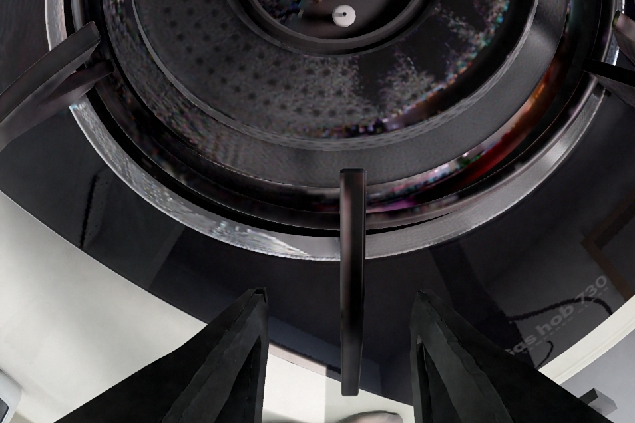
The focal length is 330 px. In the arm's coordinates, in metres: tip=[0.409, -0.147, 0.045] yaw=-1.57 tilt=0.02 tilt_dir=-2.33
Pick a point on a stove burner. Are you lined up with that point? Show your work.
Stove burner: at (229, 92)
Going straight down, the gripper lands at: (339, 238)
Gap right in the picture ≈ -0.028 m
Gap up in the picture ≈ 0.059 m
Picture right, in the arm's axes = (cos(yaw), sin(yaw)) = (cos(-1.57), sin(-1.57)) = (0.001, -1.000)
Picture up, in the arm's axes = (-sin(yaw), cos(yaw)) = (1.000, 0.001)
Move = gap right × picture right + gap up × picture up = -0.028 × (0.001, -1.000) + 0.059 × (1.000, 0.001) = (0.059, 0.028) m
Target = tip + move = (0.409, -0.147) + (0.059, 0.028) = (0.468, -0.119) m
Length of the move = √(0.059² + 0.028²) = 0.065 m
Lined up (within 0.02 m)? 0.065 ≥ 0.02, so no
